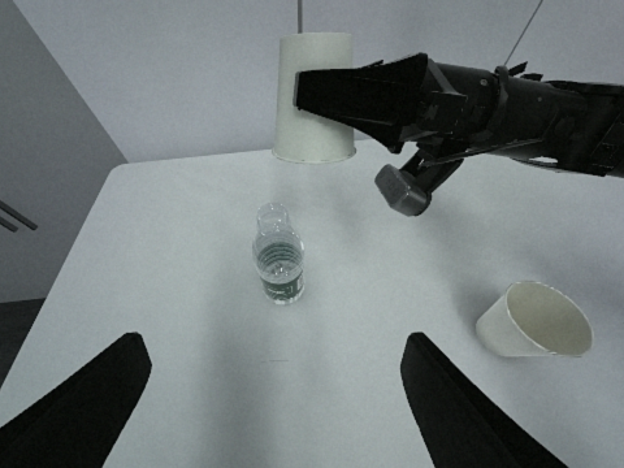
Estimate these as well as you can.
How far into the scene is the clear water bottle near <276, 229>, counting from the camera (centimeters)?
It's roughly 21.9 cm from the lens.
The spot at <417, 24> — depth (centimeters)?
The spot at <417, 24> sits about 43.4 cm away.
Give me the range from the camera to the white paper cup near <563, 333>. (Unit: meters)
Depth: 0.281 m.
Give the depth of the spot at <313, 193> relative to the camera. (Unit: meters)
It's 0.473 m away.
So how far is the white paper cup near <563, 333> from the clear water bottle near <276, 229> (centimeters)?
About 32.7 cm, straight-line.
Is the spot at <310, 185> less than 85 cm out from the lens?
Yes.
